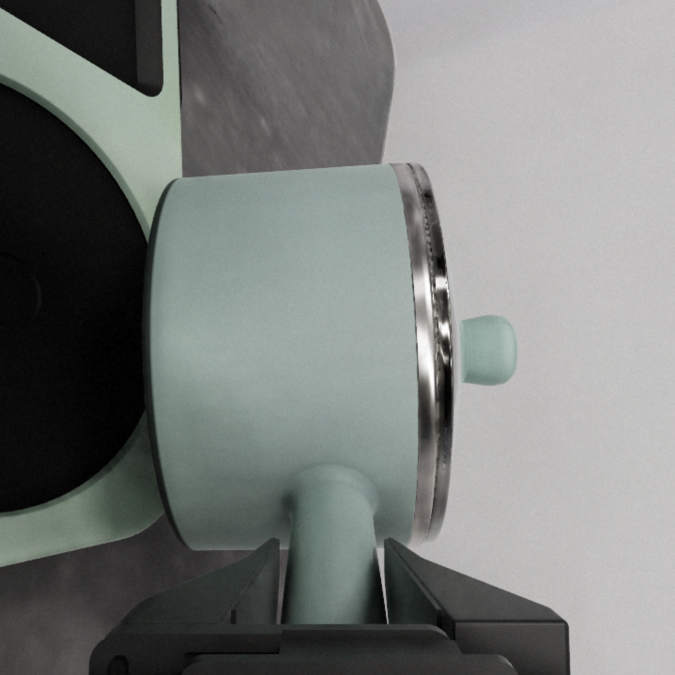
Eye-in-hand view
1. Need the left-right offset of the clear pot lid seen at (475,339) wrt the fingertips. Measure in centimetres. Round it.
right 6
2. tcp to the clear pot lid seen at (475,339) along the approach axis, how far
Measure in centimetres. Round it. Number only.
6
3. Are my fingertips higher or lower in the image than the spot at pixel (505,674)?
higher
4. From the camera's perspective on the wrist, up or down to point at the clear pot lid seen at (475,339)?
up
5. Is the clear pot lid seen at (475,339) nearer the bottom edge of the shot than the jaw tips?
no
